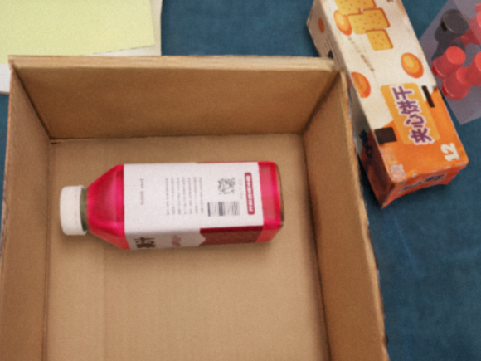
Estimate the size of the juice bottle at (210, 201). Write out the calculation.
Real size ~ 16.6 cm
Opposite edges: (80, 209), (282, 198)
Size in pixels = sqrt((282 - 80)**2 + (209 - 198)**2) = 202 px
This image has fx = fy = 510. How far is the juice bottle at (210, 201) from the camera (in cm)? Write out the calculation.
Distance from the camera = focal length * real size / size in pixels = 510 * 16.6 / 202 = 41.9 cm
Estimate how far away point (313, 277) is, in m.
0.483
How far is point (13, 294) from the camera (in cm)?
35.6
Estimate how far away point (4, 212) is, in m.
0.340
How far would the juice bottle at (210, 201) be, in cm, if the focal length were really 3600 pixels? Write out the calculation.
Distance from the camera = focal length * real size / size in pixels = 3600 * 16.6 / 202 = 295.8 cm
